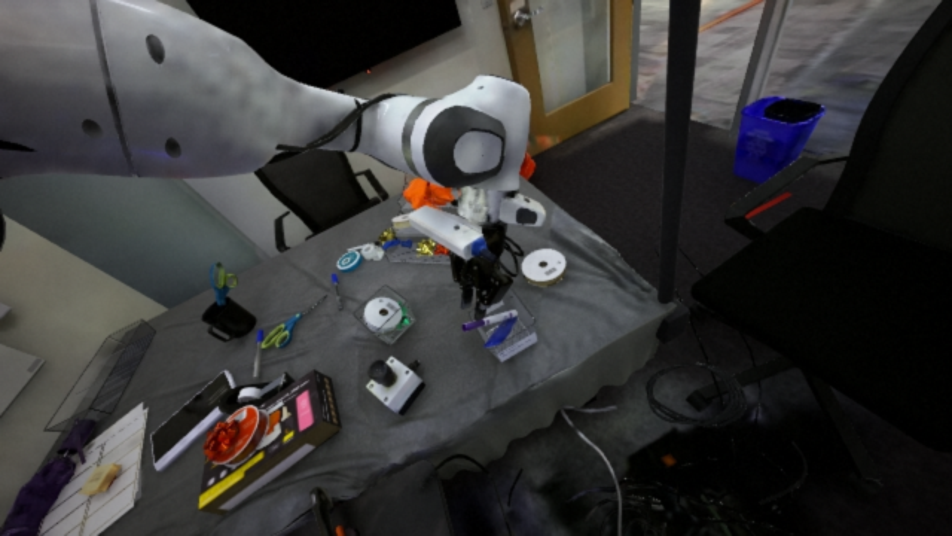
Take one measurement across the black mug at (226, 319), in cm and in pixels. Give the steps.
Actual size ≈ 12.7 cm
Endpoints: (208, 307), (246, 334)
Size in pixels = √((246 − 208)² + (334 − 307)²) = 47 px
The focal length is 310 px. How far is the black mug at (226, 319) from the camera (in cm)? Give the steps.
Depth = focal length × actual size ÷ size in pixels = 310 × 12.7 ÷ 47 = 83.8 cm
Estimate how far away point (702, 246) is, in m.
1.467
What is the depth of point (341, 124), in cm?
33.4
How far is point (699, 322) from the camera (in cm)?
123.9
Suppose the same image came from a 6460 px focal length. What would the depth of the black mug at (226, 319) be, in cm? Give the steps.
Depth = focal length × actual size ÷ size in pixels = 6460 × 12.7 ÷ 47 = 1745.6 cm
